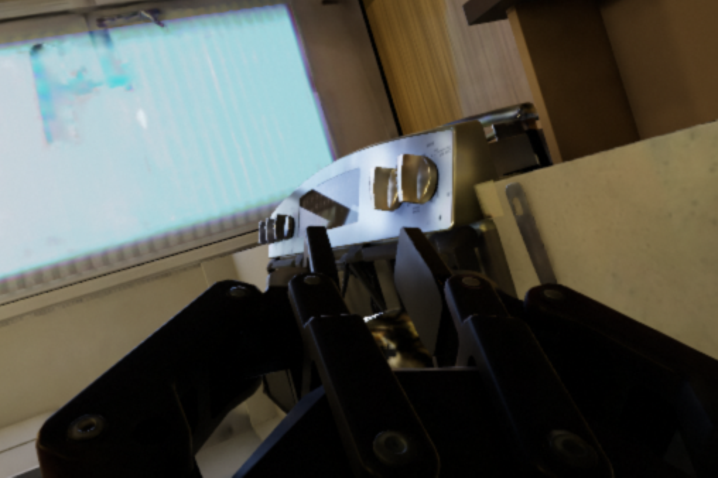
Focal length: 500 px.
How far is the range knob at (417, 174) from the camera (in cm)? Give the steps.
Real size ≈ 5.3 cm
Edges: (417, 155), (417, 203)
Size in the image = 203 − 155 = 48 px
Distance = focal length × real size ÷ size in the image = 500 × 5.3 ÷ 48 = 55.2 cm
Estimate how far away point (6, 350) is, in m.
1.651
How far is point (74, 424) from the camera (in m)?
0.078
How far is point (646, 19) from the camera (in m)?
0.490
